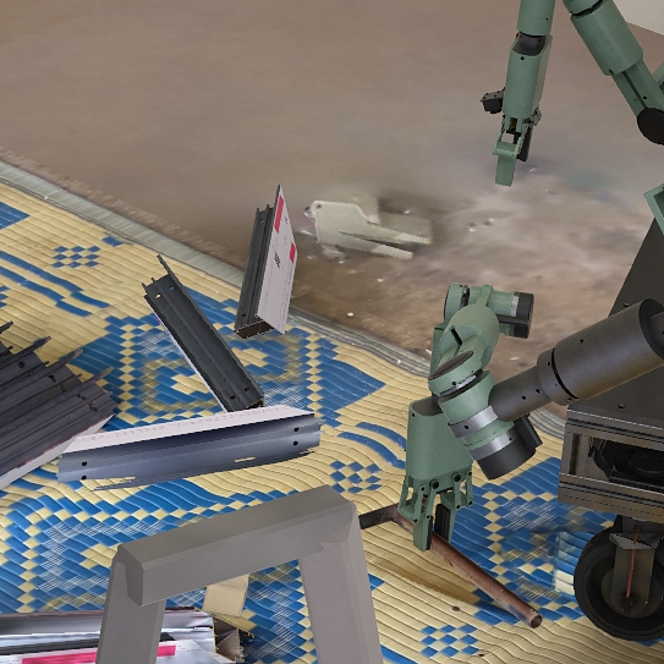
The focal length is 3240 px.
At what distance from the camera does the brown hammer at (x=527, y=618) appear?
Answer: Roughly 13.0 feet from the viewpoint.
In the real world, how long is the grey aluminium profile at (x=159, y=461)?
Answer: Approximately 1.2 feet.
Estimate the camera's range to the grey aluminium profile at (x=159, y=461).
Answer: Approximately 14.0 feet.
